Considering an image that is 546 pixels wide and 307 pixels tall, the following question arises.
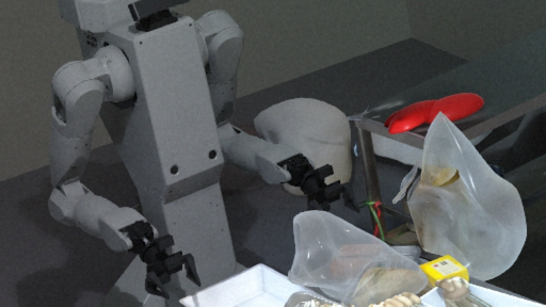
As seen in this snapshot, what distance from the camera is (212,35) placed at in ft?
14.95

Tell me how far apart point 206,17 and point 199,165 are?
0.41 metres

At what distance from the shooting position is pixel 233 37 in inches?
180.07

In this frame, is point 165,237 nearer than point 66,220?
Yes

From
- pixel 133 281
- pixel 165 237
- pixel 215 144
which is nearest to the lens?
pixel 165 237

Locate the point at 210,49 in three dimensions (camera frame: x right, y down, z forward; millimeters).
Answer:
(-170, -283, 4574)

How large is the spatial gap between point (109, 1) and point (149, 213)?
2.034 ft

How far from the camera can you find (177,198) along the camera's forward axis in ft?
15.07

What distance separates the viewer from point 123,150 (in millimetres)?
4684

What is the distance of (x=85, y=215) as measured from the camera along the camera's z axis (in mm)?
4532

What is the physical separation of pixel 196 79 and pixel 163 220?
1.363 ft

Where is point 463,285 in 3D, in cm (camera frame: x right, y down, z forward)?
(46.4, 32.1, 410.8)

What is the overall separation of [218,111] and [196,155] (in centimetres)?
29.9

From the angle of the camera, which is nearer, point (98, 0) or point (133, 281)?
point (98, 0)

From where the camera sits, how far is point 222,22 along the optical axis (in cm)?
457.9

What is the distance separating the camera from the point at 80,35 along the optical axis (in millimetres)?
4652

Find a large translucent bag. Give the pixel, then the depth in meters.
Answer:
(451,191), 4.369 meters

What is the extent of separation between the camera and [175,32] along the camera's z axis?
439.8 centimetres
